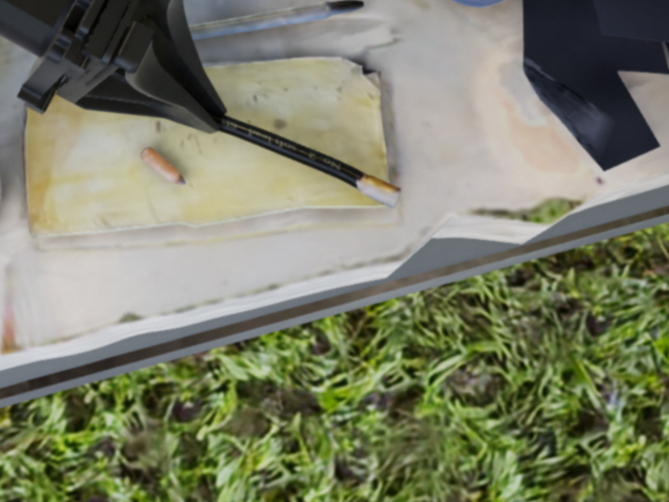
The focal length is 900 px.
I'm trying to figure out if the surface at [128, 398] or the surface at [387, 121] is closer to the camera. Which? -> surface at [387, 121]
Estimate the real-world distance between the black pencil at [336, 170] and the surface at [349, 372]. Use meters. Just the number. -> 0.799
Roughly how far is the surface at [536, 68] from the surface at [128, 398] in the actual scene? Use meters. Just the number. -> 0.853
